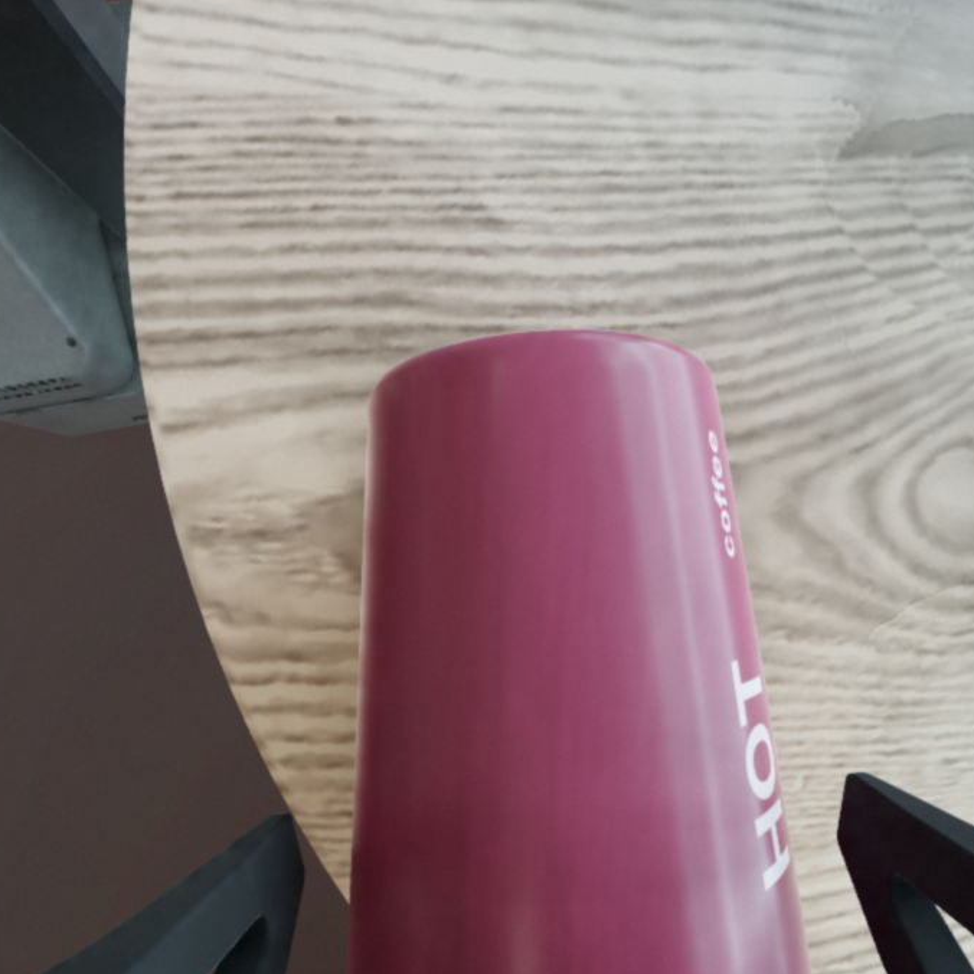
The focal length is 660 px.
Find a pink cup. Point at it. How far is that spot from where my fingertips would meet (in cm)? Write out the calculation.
Where the fingertips would meet: pixel (566, 825), depth ≈ 10.7 cm
Pink cup: pixel (640, 813), depth ≈ 8.5 cm
Forward = object depth − fingertip depth = 8.5 − 10.7 = -2.2 cm
Right of the fingertips ≈ 0.8 cm
Down from the fingertips ≈ -1.0 cm
Straight-line distance = √(forward² + right² + down²) = √((-2.2)² + 0.8² + (-1.0)²) = 2.5 cm
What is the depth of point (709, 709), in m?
0.091
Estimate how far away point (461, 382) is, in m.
0.093
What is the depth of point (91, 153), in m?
0.684
